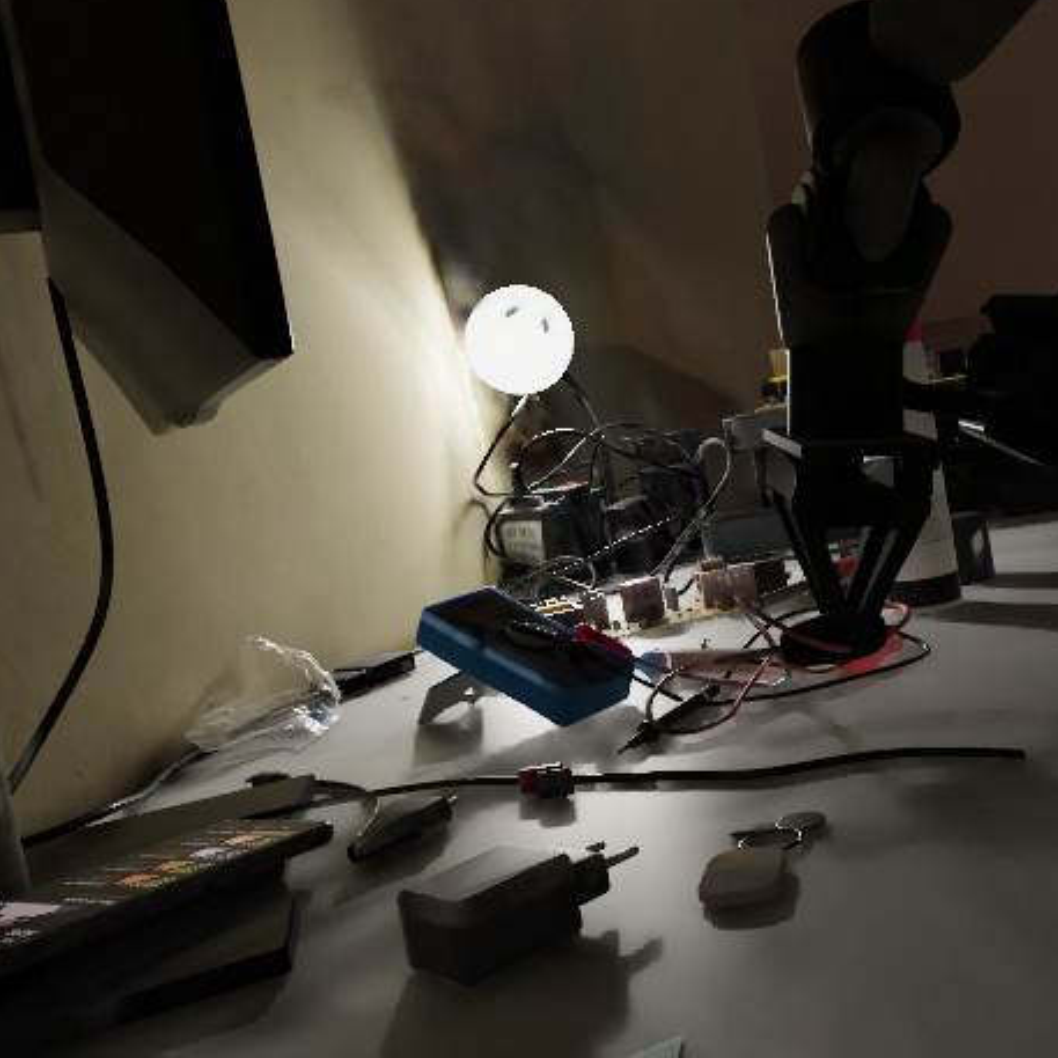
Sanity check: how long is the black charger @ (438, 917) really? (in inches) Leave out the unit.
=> 3.5
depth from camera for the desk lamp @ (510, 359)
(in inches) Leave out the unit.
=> 55.5
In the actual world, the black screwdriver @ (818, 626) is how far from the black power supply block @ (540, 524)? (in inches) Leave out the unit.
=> 28.2
